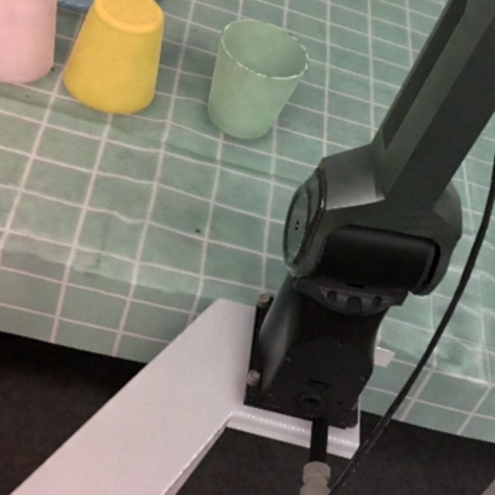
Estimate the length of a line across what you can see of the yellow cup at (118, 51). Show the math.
Real size ≈ 6.8 cm
Edge pixels: (78, 35), (158, 67)
Size in pixels = sqrt((158 - 78)^2 + (67 - 35)^2) = 86 px
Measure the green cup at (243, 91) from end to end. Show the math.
Real size ≈ 10.3 cm
Edge pixels: (223, 132), (276, 26)
Size in pixels = sqrt((276 - 223)^2 + (132 - 26)^2) = 119 px
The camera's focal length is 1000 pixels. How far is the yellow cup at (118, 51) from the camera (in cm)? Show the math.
Depth = focal length * real size / size in pixels = 1000 * 6.8 / 86 = 79.1 cm
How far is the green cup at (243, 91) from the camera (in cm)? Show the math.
Depth = focal length * real size / size in pixels = 1000 * 10.3 / 119 = 86.6 cm
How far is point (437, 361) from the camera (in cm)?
77.9
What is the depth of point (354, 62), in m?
1.026
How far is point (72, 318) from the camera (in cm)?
74.5
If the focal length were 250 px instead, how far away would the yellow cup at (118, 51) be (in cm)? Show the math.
Depth = focal length * real size / size in pixels = 250 * 6.8 / 86 = 19.8 cm
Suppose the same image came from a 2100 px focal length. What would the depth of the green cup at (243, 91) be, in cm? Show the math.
Depth = focal length * real size / size in pixels = 2100 * 10.3 / 119 = 181.8 cm
